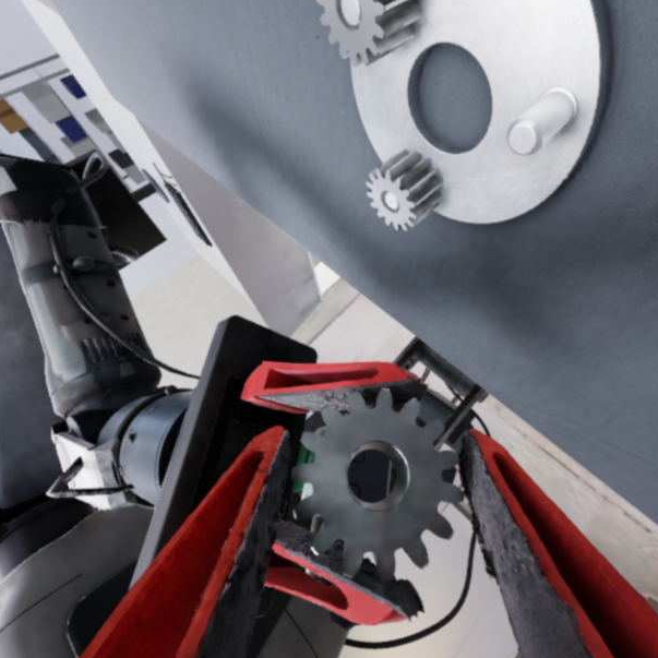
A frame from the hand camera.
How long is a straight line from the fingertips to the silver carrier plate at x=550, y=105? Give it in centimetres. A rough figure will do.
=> 14
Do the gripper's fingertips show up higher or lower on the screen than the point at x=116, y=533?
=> Higher
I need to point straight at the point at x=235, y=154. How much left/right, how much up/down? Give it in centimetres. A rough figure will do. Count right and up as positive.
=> (-16, 11)
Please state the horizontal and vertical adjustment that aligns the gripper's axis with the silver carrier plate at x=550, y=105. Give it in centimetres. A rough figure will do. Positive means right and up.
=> (7, 10)
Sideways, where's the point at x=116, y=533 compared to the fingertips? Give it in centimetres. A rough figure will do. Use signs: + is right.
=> -27
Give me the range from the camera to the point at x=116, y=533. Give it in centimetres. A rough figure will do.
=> 37
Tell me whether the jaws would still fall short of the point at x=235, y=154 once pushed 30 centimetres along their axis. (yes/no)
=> Yes
